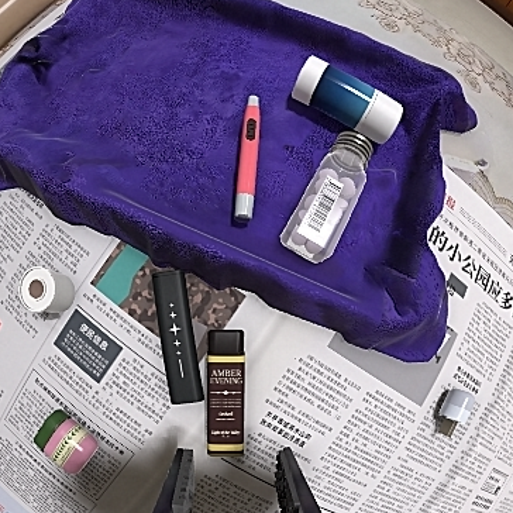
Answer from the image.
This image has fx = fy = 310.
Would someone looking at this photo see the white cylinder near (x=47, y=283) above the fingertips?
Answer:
Yes
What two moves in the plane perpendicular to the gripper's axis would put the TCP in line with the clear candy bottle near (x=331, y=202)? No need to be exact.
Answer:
Right 6cm and up 13cm
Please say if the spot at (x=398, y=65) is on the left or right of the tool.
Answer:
Right
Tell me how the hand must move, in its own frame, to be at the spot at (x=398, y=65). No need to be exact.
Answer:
Right 14cm, up 25cm and forward 7cm
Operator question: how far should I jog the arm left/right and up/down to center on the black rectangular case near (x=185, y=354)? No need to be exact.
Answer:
Left 3cm and up 4cm
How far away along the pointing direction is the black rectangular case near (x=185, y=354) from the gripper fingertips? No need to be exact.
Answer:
Around 6cm
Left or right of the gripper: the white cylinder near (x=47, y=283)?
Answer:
Left
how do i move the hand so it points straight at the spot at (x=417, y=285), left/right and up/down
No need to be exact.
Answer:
Right 11cm and up 8cm
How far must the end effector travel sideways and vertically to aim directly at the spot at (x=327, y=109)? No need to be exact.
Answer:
Right 7cm and up 20cm
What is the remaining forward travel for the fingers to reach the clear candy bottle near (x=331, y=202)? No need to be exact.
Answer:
Around 5cm
